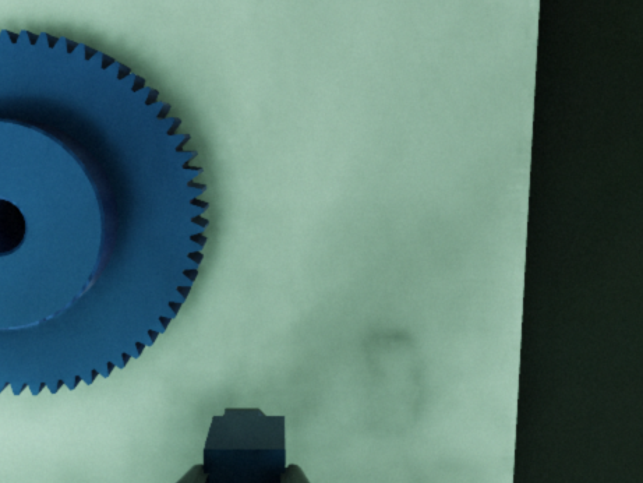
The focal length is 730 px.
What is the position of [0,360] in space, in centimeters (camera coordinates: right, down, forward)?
(-5.6, 2.1, 12.4)

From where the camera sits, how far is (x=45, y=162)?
110mm

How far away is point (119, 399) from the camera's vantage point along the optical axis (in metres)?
0.14

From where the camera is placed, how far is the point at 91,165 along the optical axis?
0.376 ft

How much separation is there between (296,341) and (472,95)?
0.06m

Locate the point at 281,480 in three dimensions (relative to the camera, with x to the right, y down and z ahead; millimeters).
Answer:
(-6, 33, 102)

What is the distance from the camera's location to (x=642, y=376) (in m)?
0.15

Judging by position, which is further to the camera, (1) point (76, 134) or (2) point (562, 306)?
(2) point (562, 306)

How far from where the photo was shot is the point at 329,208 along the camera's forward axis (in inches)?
5.30

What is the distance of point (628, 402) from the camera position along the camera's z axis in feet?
0.50

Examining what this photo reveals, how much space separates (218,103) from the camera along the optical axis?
0.13 metres

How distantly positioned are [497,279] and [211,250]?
0.176 ft

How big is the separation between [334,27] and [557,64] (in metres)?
0.04

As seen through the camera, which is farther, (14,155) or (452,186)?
(452,186)

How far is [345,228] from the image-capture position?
0.14m

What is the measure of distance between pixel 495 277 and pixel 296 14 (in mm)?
61
